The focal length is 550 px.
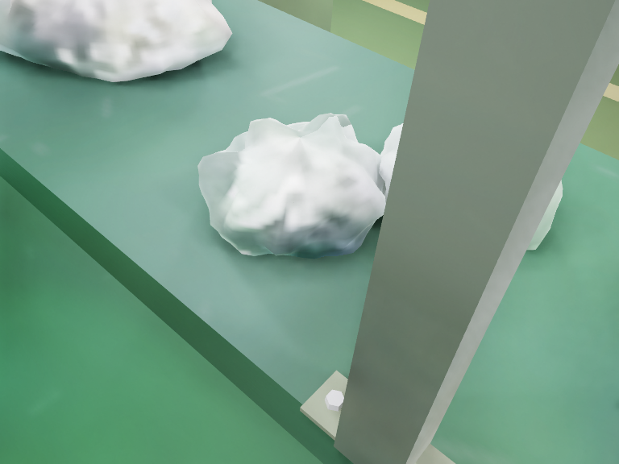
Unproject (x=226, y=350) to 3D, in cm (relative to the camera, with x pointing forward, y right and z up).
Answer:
(34.7, -5.2, -7.4)

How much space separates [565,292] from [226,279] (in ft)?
0.798

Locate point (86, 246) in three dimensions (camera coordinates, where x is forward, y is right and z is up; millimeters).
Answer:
(401, -162, -11)

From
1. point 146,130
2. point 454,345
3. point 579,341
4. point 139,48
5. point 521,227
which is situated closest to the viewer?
point 521,227

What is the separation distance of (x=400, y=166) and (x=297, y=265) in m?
0.241

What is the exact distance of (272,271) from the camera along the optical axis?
39.5 centimetres

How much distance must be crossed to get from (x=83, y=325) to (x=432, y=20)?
0.301m

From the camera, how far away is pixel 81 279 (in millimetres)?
380

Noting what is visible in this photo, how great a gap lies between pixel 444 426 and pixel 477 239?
0.195 m

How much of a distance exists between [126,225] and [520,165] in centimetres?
34.0

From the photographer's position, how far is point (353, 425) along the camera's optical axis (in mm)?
278

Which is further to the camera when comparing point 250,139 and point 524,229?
point 250,139

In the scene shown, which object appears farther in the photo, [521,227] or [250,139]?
[250,139]

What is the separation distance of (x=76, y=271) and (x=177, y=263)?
0.227ft

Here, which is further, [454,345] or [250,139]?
[250,139]

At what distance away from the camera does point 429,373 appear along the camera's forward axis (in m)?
0.211

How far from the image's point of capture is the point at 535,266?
0.415 m

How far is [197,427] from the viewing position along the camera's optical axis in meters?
0.310

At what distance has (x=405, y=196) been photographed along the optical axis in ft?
0.564

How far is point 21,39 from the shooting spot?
54.8cm

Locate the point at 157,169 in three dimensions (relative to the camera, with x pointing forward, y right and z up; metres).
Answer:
(0.468, -0.129, 0.053)

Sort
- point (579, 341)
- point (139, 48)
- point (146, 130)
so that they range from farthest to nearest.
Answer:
point (139, 48) > point (146, 130) > point (579, 341)

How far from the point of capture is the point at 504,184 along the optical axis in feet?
0.477
